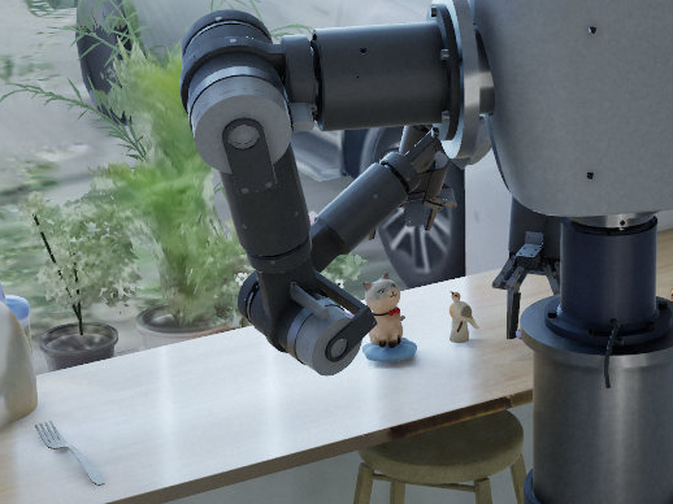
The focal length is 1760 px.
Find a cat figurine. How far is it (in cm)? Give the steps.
Position in the image: (385, 308)
Edge pixels: (369, 283), (393, 360)
Apparent span = √((393 - 369)² + (360 - 283)²) = 81 px
True span ≈ 11.1 cm
Distance from the camera = focal length · true span / apparent span = 1760 · 11.1 / 81 = 241.2 cm
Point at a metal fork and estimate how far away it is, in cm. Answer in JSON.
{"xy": [96, 477], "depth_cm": 208.0}
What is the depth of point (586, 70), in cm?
169.2
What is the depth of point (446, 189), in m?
2.40
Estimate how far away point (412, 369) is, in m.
2.37
